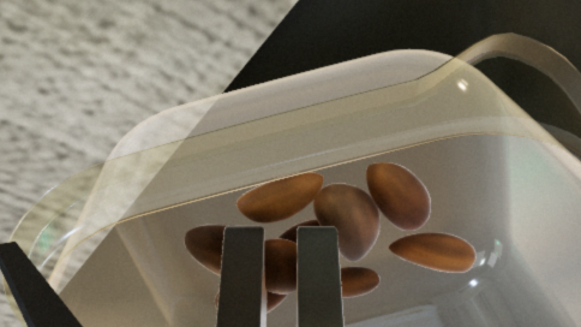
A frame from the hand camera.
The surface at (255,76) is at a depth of 12.8 cm.
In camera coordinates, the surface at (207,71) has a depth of 12.5 cm.
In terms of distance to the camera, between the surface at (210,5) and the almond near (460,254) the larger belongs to the almond near (460,254).
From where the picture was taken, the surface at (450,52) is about 12.8 cm away.
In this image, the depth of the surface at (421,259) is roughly 15.1 cm.
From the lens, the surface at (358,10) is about 12.2 cm away.
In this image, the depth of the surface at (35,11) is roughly 11.5 cm.
